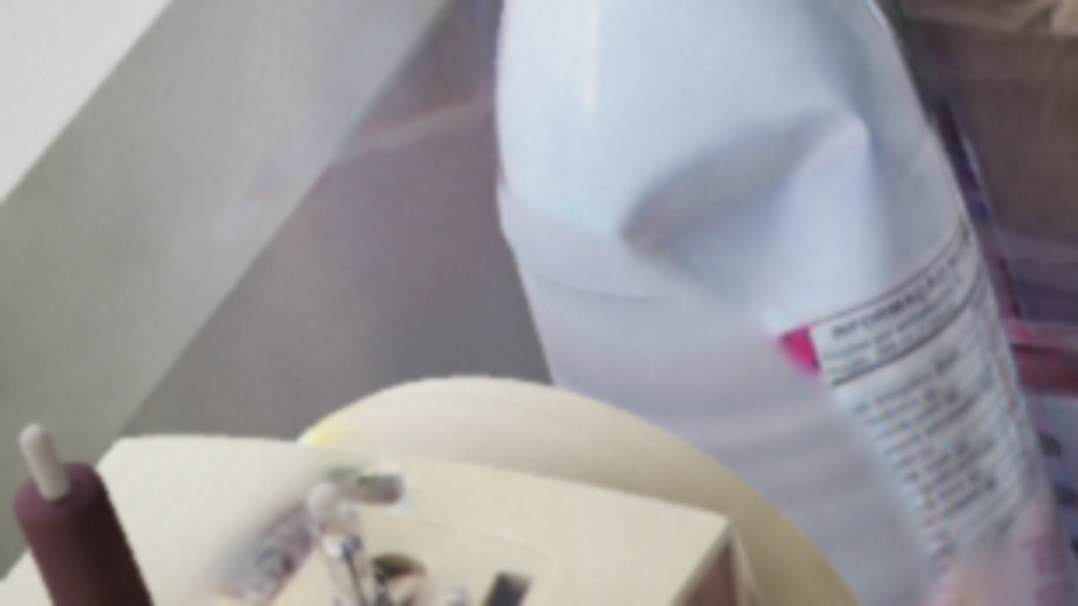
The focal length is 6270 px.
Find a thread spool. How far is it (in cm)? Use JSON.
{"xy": [78, 537], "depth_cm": 86.2}
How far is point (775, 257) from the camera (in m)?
1.151
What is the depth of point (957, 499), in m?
1.186
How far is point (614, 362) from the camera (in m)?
1.163
